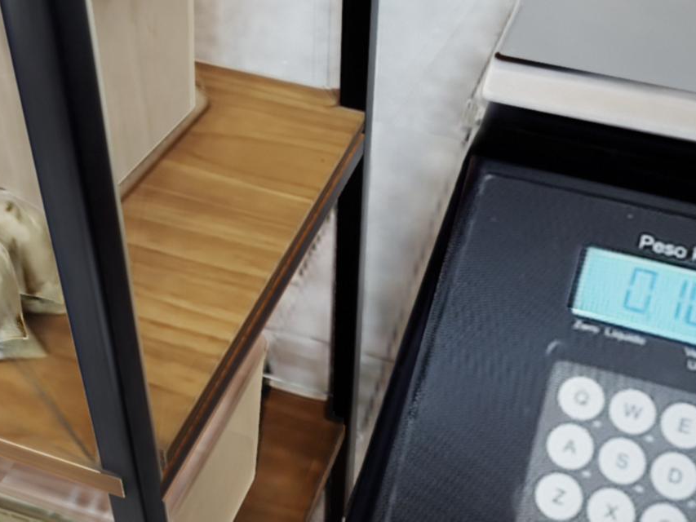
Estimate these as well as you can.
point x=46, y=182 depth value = 0.315 m.
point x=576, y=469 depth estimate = 0.286 m.
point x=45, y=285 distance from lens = 0.491 m.
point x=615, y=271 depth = 0.306 m.
